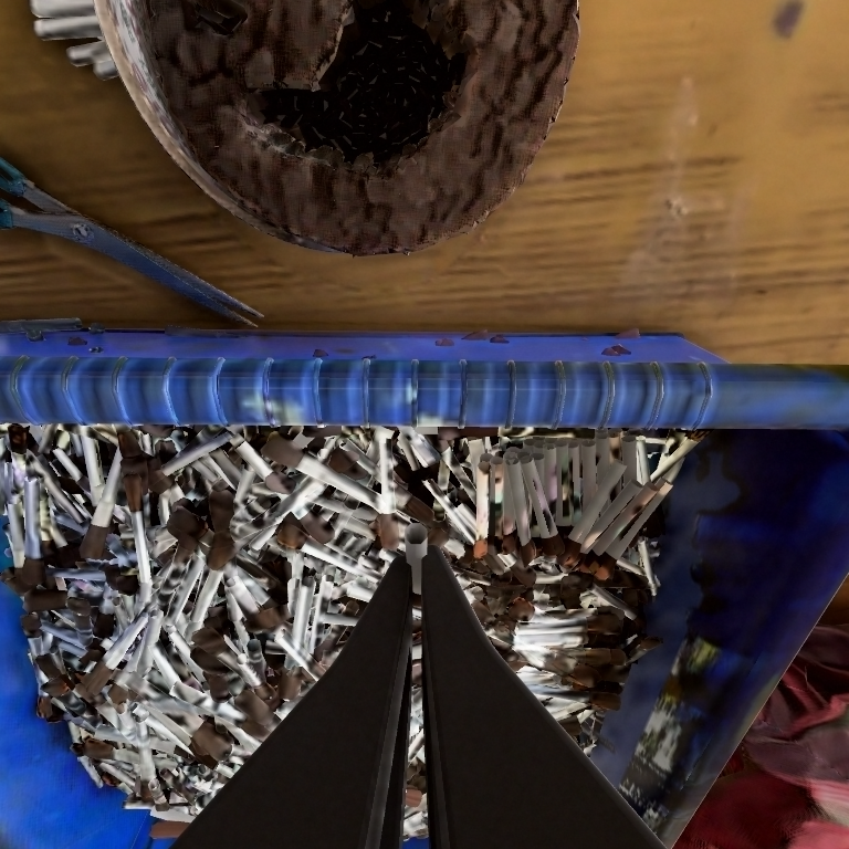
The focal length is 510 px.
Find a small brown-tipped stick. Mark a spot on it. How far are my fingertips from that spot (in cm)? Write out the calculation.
Where the fingertips would meet: pixel (417, 574), depth ~ 9.6 cm
Small brown-tipped stick: pixel (612, 513), depth ~ 14.2 cm
Forward = object depth - fingertip depth = 14.2 - 9.6 = 4.6 cm
Right of the fingertips ~ 5.4 cm
Down from the fingertips ~ -0.4 cm
Total distance = sqrt(forward**2 + right**2 + down**2) = sqrt(4.6**2 + 5.4**2 + (-0.4)**2) = 7.1 cm
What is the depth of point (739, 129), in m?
0.129
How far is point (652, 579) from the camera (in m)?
0.167
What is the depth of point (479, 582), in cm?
16.2
